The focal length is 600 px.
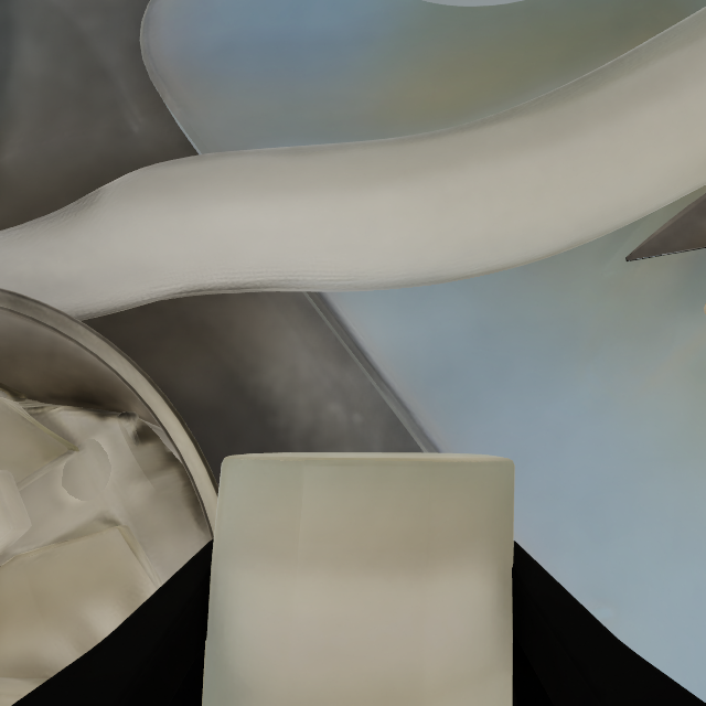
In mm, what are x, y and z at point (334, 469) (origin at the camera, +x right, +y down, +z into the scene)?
(-3, 16, 86)

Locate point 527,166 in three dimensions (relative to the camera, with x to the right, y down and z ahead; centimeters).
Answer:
(4.6, -5.0, 16.1)

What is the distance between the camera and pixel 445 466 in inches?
3.43

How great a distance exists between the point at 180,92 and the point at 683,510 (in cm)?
22.0

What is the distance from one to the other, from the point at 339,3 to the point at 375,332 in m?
0.120

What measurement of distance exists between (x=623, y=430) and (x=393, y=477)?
0.456 feet

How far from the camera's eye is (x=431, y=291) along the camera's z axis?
8.00 inches

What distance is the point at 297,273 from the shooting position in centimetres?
17.1

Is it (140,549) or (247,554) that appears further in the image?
(140,549)

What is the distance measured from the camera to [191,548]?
0.171 metres

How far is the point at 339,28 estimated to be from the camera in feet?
0.706

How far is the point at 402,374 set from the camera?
0.655 feet

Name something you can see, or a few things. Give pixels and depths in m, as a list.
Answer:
- large knife [694,230]: 0.203 m
- long white radish [573,192]: 0.163 m

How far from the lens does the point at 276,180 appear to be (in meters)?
0.164

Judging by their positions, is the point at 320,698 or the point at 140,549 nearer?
the point at 320,698

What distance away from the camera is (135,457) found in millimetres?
179

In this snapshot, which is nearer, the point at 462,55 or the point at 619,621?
the point at 619,621

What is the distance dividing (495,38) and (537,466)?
0.492 feet
